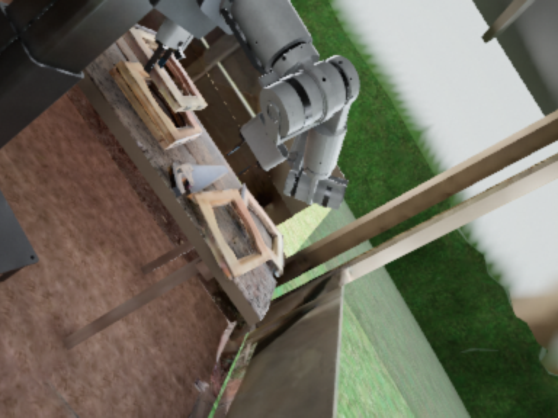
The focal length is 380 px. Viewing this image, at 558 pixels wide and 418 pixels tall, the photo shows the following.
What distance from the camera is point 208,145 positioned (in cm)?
162.7

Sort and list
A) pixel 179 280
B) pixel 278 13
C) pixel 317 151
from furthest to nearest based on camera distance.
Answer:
pixel 179 280 > pixel 317 151 > pixel 278 13

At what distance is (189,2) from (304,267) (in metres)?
2.031

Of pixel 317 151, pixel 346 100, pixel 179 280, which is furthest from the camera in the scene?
pixel 179 280

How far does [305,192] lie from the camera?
921 mm

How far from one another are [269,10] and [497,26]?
215.6 cm

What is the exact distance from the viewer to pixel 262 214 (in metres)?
1.693

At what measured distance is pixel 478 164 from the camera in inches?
86.48

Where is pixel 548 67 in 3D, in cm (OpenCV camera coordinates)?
(148.7, -78.2, 218.0)

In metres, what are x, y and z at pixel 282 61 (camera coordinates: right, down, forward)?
(0.005, -0.236, 0.615)

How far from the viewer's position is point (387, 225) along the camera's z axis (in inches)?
93.05

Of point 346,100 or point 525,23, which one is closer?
point 346,100

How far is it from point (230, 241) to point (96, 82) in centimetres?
64.2

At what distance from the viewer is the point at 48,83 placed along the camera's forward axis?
76.4cm

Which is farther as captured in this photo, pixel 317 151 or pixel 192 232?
pixel 192 232

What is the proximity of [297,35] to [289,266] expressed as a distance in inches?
79.48

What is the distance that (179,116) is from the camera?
1423mm

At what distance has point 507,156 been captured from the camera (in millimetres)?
2167

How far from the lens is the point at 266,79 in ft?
2.047

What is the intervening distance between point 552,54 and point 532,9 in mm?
259

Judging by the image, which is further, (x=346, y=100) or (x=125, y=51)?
(x=125, y=51)

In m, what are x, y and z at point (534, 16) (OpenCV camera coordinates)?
(1.316, -0.994, 2.037)

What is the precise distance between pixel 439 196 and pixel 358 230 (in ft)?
1.653
